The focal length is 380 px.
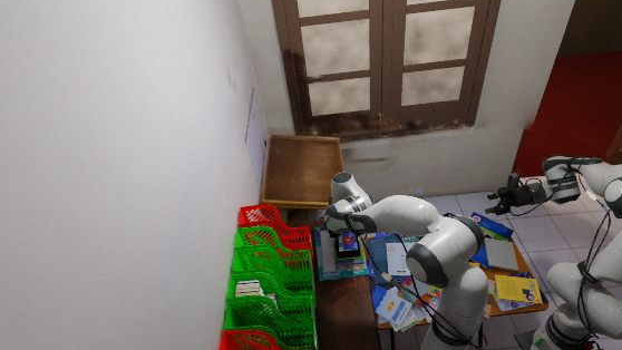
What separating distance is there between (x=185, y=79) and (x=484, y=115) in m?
2.030

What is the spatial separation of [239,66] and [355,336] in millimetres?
1237

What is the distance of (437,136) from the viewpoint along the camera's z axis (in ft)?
8.158

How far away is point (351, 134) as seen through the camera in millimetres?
2464

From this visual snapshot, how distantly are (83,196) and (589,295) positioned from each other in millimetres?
1318

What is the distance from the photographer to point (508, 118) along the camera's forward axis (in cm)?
243.8

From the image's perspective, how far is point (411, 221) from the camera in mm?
959

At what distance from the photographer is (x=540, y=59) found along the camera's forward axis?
2.161 m

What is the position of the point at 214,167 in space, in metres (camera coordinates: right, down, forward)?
(-0.303, -0.023, 1.193)

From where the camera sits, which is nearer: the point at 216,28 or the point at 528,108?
the point at 216,28

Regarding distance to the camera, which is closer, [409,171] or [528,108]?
[528,108]

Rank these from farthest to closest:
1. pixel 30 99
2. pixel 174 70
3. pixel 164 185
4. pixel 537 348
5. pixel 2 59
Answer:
1. pixel 537 348
2. pixel 174 70
3. pixel 164 185
4. pixel 30 99
5. pixel 2 59

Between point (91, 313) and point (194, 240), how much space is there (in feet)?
1.369

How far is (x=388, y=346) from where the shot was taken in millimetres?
2149

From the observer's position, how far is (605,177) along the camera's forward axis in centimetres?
118.0

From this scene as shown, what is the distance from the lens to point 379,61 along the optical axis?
2.125m

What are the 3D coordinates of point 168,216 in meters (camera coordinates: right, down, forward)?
(-0.309, 0.091, 0.828)

